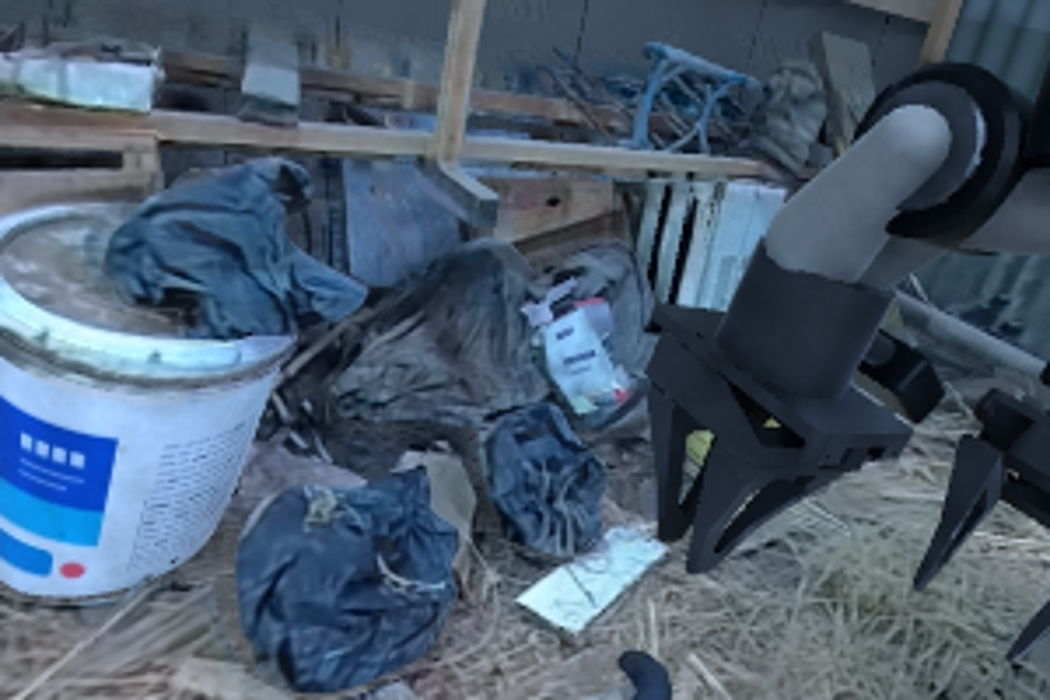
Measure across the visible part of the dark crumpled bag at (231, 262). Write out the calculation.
True span ~ 16.0 cm
Endpoints: (217, 168), (243, 332)
Span in pixels = sqrt((243 - 217)**2 + (332 - 168)**2) = 166 px
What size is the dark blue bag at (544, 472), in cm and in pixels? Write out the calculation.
True span ~ 19.7 cm
Endpoints: (544, 403), (544, 552)
Span in pixels = 552 - 403 = 149 px
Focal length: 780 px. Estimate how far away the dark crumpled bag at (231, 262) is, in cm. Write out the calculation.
Depth = focal length * true span / span in pixels = 780 * 16.0 / 166 = 75.2 cm
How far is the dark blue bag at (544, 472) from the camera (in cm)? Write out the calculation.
Depth = focal length * true span / span in pixels = 780 * 19.7 / 149 = 103.1 cm
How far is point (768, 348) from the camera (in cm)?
29.5
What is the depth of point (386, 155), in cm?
110.1
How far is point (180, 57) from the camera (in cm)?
113.7
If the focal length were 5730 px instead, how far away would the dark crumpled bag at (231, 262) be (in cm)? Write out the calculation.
Depth = focal length * true span / span in pixels = 5730 * 16.0 / 166 = 552.3 cm
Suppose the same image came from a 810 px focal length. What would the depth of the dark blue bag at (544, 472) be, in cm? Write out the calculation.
Depth = focal length * true span / span in pixels = 810 * 19.7 / 149 = 107.1 cm
